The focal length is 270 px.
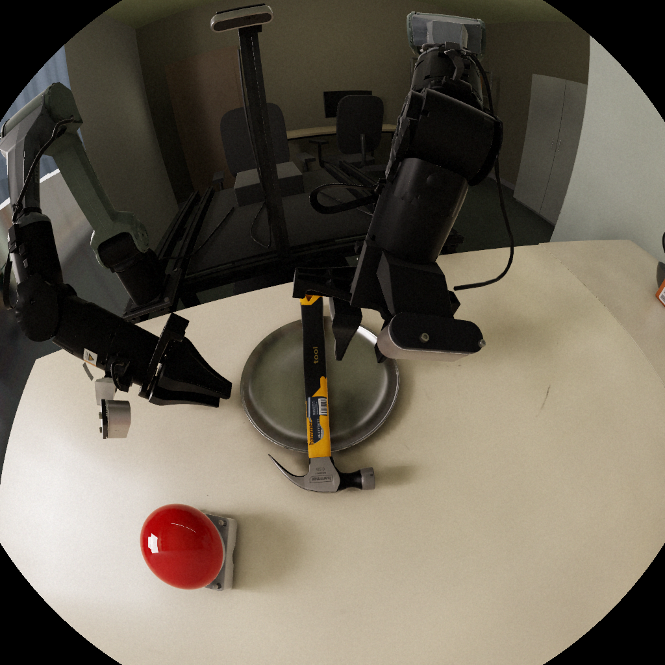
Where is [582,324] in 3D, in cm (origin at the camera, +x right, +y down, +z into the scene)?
(48.5, -1.6, 36.7)

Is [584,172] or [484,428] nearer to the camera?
[484,428]

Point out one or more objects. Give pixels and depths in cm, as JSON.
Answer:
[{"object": "red button", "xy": [191, 560], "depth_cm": 14.7}]

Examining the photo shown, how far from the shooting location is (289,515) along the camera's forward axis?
23.2 cm

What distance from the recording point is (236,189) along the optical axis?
759 millimetres

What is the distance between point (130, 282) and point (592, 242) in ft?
4.26

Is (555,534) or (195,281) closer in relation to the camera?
(555,534)

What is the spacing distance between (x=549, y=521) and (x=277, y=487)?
317mm

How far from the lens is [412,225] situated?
163 millimetres

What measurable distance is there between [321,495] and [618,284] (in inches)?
34.69

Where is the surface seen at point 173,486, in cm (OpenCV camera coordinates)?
(-18.9, 18.4, 24.8)

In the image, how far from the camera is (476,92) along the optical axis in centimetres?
11.4

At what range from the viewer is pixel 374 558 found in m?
0.20

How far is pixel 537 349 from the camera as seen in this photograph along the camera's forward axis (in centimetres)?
34.4

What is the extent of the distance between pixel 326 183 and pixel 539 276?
77.1 centimetres

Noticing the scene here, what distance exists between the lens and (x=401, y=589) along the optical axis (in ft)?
0.56

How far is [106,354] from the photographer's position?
0.19 m
